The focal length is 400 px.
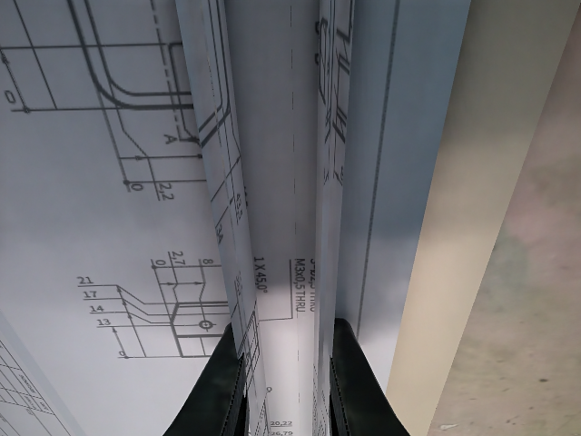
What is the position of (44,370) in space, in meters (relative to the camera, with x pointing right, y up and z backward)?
(-0.067, -0.041, -0.110)

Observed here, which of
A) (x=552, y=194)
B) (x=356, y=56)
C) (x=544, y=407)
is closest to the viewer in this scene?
(x=356, y=56)

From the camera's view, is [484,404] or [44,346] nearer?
[44,346]

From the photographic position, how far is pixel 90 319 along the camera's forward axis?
9.8 centimetres

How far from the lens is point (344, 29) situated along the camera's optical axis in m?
0.05

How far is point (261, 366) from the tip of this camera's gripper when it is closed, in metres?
0.01

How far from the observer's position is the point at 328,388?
92mm

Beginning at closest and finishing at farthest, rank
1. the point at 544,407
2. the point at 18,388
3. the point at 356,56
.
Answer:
the point at 356,56
the point at 18,388
the point at 544,407

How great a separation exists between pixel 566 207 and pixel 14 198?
0.12 meters

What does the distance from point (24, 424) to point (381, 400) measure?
0.444ft

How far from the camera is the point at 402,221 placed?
0.08 meters

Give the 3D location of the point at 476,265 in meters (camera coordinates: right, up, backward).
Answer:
(0.050, -0.013, -0.108)

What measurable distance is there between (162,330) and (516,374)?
0.12m

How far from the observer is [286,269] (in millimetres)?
88

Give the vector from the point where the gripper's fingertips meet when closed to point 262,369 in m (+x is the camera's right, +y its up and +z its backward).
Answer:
(-0.007, -0.011, -0.007)

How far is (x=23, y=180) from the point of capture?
7.4cm

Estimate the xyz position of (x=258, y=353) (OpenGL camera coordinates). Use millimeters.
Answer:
(-8, -34, -101)

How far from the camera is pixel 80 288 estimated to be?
91mm

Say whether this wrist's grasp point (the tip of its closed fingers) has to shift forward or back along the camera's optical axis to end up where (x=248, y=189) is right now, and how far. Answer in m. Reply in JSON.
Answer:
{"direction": "back", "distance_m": 0.026}

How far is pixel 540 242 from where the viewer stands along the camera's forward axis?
10.6 centimetres

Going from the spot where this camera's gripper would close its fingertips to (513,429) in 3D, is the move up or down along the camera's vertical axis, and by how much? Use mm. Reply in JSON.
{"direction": "down", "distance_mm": 57}

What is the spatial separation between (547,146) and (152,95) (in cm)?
8.2

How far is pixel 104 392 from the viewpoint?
0.12 metres

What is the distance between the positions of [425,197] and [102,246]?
6.5cm

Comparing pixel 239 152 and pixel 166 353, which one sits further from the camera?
pixel 166 353

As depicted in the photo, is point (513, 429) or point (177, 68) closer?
point (177, 68)
